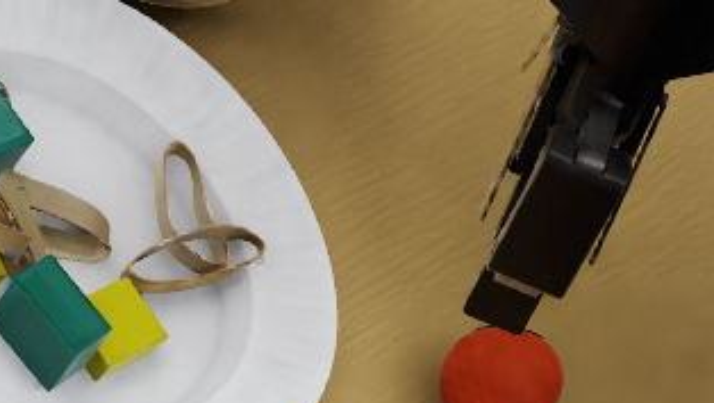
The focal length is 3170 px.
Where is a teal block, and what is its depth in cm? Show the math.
Location: (57, 324)
Edge pixels: (13, 352), (84, 293)
Span in pixels = √((84 − 13)² + (352 − 293)²) = 92 px
Physical span ≈ 3.3 cm
Depth = focal length × physical span / span in pixels = 3170 × 3.3 / 92 = 113.7 cm
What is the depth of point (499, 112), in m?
1.300
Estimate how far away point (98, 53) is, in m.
1.176
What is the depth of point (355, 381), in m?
1.184
